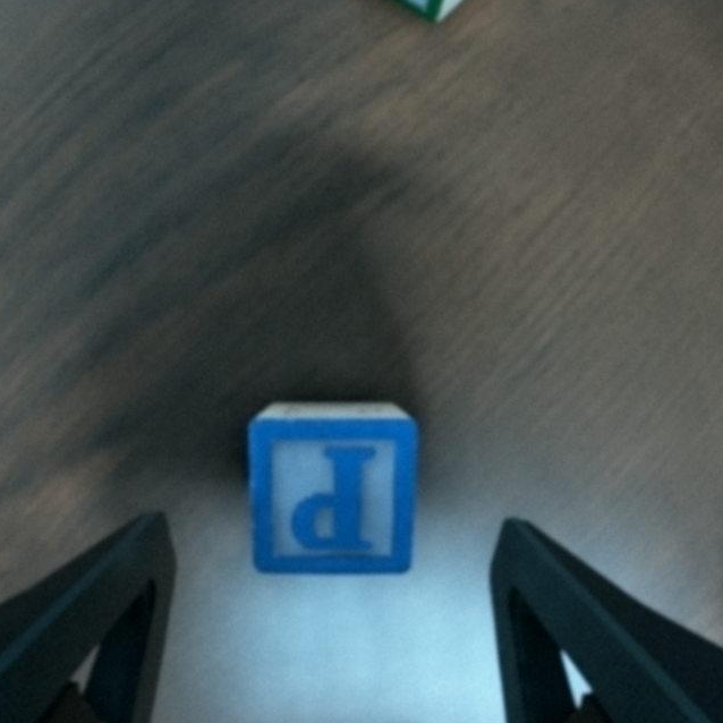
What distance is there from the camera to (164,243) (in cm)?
12.0

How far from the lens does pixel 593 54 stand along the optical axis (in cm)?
12.5

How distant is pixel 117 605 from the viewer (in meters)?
0.062

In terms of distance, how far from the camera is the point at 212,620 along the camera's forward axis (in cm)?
12.2

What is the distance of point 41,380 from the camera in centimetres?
11.8

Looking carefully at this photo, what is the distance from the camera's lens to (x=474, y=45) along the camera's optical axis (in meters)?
0.123

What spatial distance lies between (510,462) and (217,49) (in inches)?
5.19

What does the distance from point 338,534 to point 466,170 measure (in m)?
0.091

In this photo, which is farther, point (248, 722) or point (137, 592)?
point (248, 722)

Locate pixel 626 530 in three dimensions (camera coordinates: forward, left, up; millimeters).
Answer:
(128, -75, -46)

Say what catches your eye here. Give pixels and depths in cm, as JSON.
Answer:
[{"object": "blue block", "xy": [312, 512], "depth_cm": 9.2}]

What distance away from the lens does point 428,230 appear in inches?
4.85

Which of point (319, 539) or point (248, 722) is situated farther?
point (248, 722)

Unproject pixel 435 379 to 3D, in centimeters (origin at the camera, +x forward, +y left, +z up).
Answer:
(12.4, -1.8, -0.4)

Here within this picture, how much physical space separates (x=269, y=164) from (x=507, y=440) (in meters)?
0.089

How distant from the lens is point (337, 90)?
12.1 cm

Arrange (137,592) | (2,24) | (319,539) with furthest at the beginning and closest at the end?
(2,24) → (319,539) → (137,592)

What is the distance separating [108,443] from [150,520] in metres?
0.052
